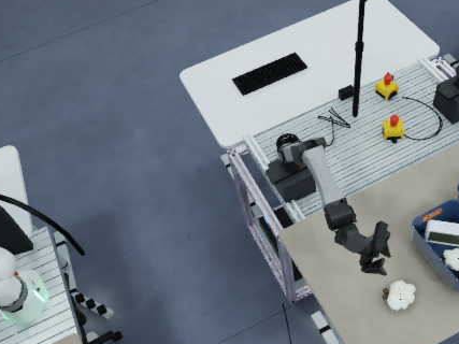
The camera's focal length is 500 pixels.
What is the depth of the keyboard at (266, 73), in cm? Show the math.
True size ≈ 35.4 cm
Edge pixels: (237, 87), (301, 59)
Size in the image = √((301 − 237)² + (87 − 59)²) = 70 px
Distance = focal length × true size ÷ size in the image = 500 × 35.4 ÷ 70 = 252.9 cm
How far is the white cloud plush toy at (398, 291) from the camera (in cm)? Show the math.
True size ≈ 8.6 cm
Edge pixels: (392, 283), (408, 305)
Size in the image = √((408 − 392)² + (305 − 283)²) = 27 px
Distance = focal length × true size ÷ size in the image = 500 × 8.6 ÷ 27 = 159.3 cm
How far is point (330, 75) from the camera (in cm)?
246.2
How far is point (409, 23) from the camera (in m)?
2.605
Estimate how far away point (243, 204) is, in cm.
258.7
